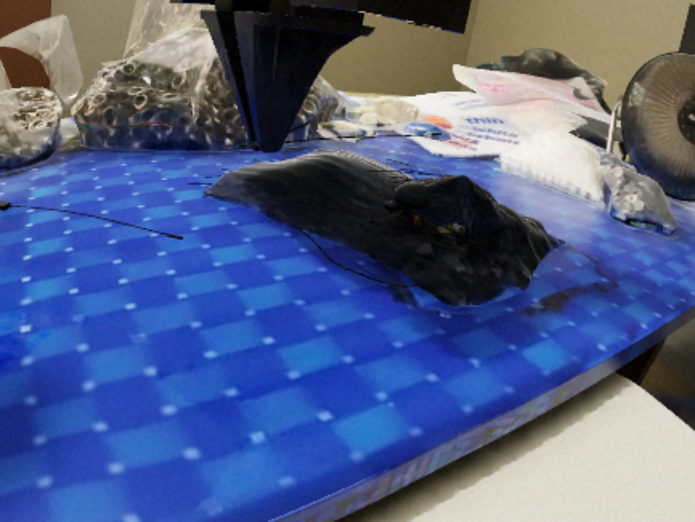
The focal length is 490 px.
In this photo, of the surface at (x=623, y=410) and the black desk fan near (x=689, y=145), the more distant one is the black desk fan near (x=689, y=145).
The surface at (x=639, y=135) is at a depth of 0.514 m.
Comparing the surface at (x=317, y=84) with the surface at (x=289, y=87), the nearer to the camera is the surface at (x=289, y=87).
Of the surface at (x=251, y=169) and the surface at (x=638, y=481), the shallower in depth is the surface at (x=638, y=481).
